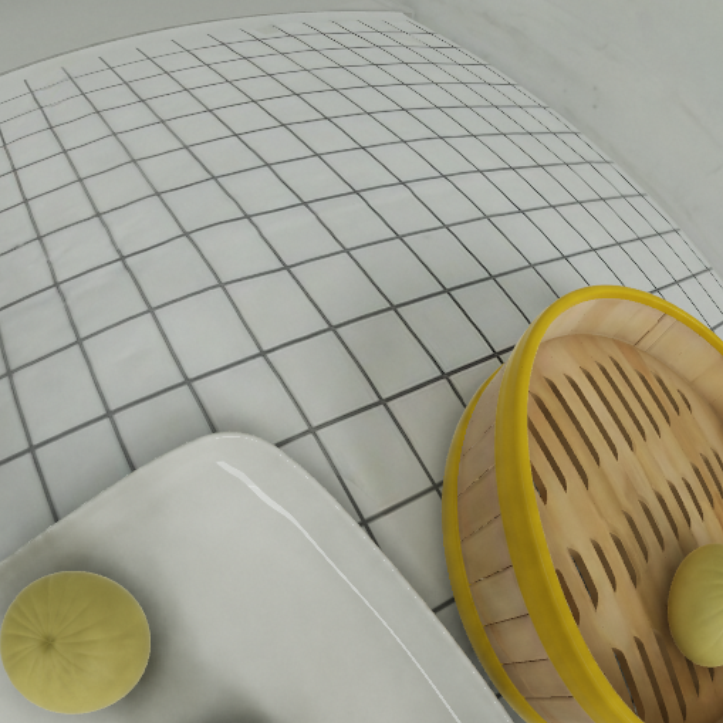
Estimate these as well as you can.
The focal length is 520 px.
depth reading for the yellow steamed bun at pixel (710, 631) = 0.17 m
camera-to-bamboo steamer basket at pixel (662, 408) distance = 0.27 m
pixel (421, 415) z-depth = 0.25 m
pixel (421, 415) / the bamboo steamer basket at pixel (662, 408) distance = 0.15 m
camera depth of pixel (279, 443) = 0.22 m
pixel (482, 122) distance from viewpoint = 0.46 m
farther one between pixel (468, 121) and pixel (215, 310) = pixel (468, 121)
